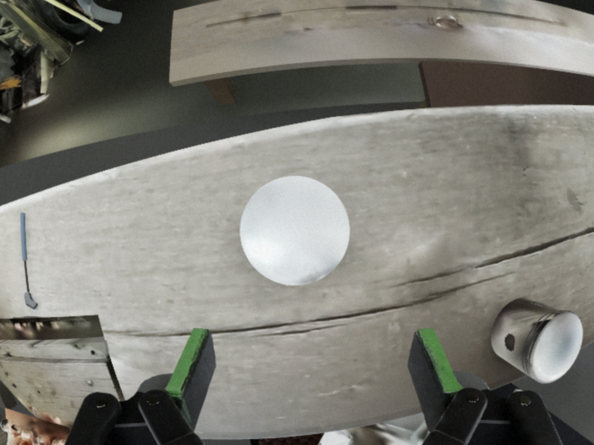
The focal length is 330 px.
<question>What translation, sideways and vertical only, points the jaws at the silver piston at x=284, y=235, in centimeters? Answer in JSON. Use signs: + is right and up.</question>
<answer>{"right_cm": -1.6, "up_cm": 2.4}</answer>
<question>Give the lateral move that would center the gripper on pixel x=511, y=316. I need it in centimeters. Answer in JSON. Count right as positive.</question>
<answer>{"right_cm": 18.9}</answer>
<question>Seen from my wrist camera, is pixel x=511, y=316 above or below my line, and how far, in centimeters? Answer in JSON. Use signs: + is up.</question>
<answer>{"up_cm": -7.6}</answer>
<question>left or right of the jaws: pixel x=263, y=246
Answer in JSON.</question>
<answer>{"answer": "left"}</answer>
